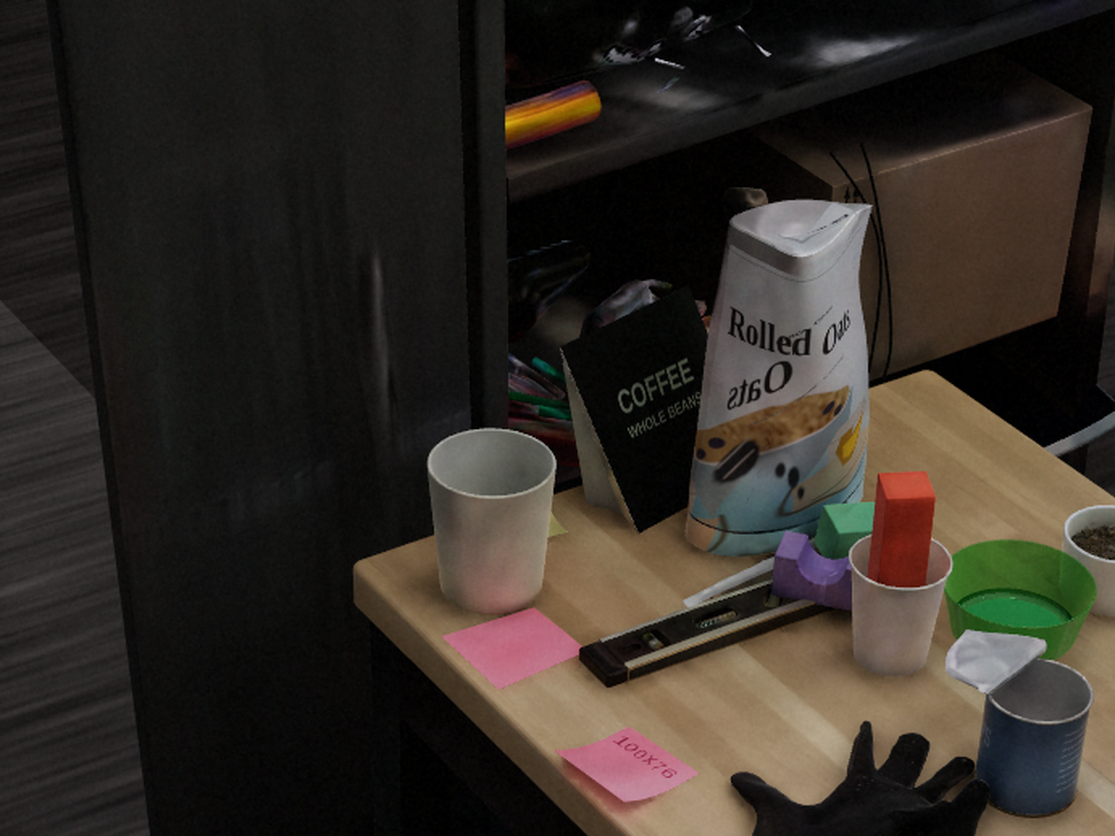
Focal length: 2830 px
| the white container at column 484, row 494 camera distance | 7.3 feet |
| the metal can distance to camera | 6.6 feet |
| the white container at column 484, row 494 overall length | 0.5 feet |
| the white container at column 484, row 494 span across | 0.3 feet |
